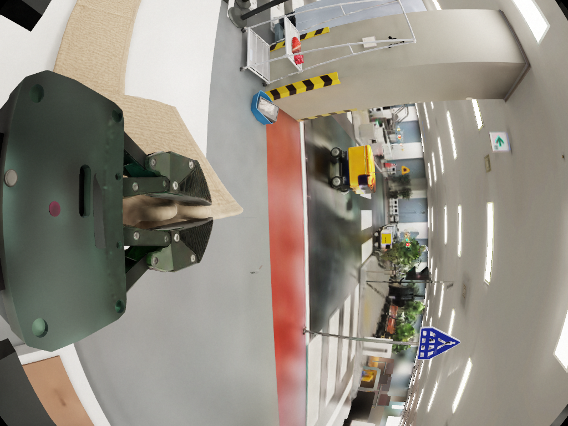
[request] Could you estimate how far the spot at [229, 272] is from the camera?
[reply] 179.5 centimeters
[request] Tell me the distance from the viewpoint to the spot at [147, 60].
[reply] 42.1 centimeters
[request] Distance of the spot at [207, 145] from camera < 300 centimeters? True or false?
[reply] true
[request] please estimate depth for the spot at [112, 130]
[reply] 6.6 centimeters
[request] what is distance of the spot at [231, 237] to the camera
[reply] 183.1 centimeters
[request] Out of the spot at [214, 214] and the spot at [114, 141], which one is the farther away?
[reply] the spot at [214, 214]
